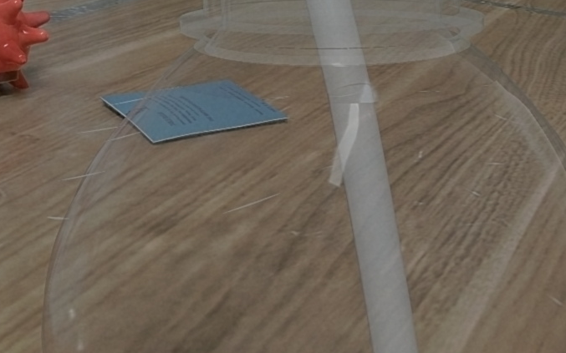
- the spot at pixel <32, 297> range from camera: 27.8 cm
- farther of the spot at pixel <164, 32> and the spot at pixel <24, 330>: the spot at pixel <164, 32>
- the spot at pixel <539, 30> depth estimate: 67.7 cm
- straight-line distance the spot at pixel <164, 32> to the spot at pixel <558, 13>: 36.4 cm
